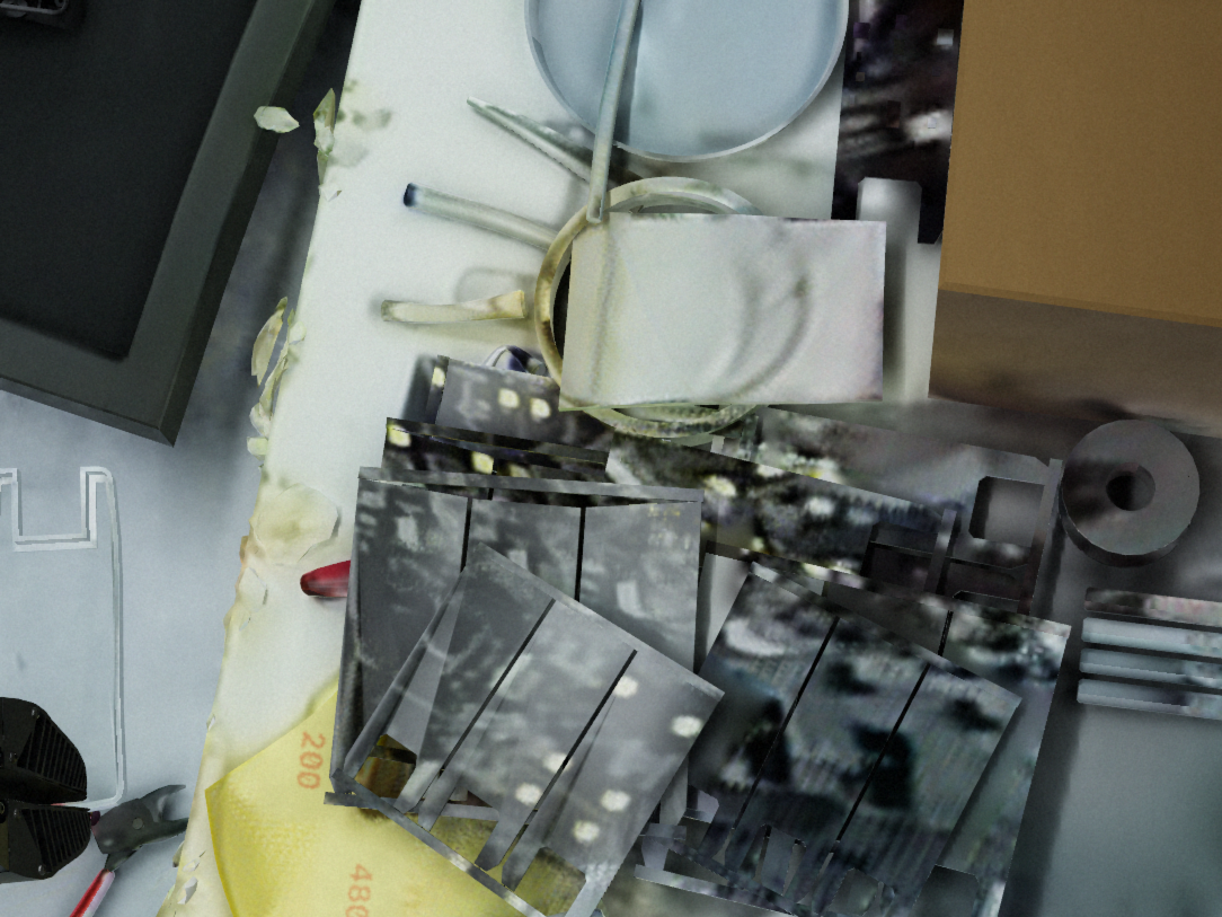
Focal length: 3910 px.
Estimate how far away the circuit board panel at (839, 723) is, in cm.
122.8
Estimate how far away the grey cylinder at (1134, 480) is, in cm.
128.6
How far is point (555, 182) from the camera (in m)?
1.30
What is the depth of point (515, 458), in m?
1.27
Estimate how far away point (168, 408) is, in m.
1.29
